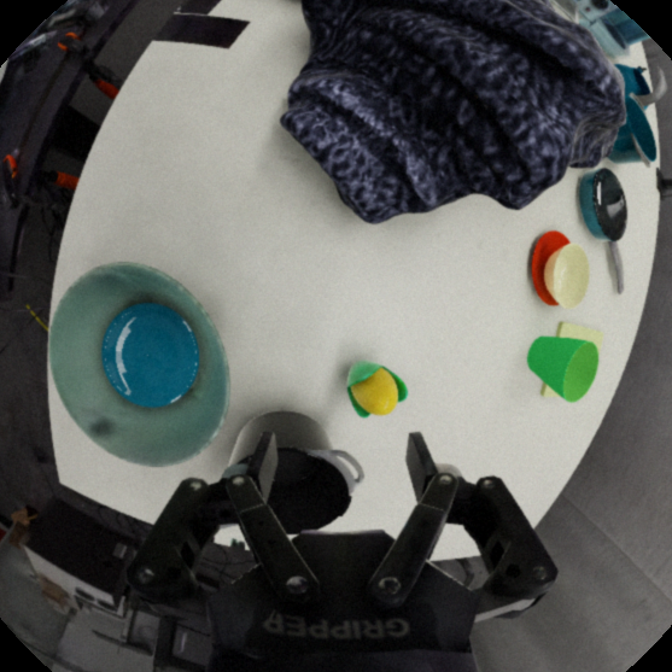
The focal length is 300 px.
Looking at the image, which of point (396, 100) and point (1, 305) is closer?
point (396, 100)

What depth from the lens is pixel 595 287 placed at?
344 mm

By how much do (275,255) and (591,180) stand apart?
1.426 feet

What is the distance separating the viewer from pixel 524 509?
44.1 centimetres

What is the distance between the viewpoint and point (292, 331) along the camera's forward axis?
11.28 inches

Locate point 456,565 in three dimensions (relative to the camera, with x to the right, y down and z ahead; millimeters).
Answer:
(465, 883, 859)

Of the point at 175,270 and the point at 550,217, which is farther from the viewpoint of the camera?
the point at 550,217

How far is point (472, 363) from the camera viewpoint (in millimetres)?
330

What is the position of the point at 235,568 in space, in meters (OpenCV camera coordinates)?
(-0.598, 1.370, 1.334)

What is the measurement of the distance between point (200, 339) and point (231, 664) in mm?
262

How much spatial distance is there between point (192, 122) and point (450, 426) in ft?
1.471

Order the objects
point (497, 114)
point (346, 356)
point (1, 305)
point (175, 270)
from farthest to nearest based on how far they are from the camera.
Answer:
point (1, 305) > point (346, 356) > point (175, 270) > point (497, 114)

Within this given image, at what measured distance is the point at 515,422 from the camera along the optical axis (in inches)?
14.53

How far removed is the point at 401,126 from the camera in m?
0.176

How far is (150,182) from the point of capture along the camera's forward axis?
0.746 feet

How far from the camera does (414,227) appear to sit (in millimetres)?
281

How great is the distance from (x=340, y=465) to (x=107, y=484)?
334mm
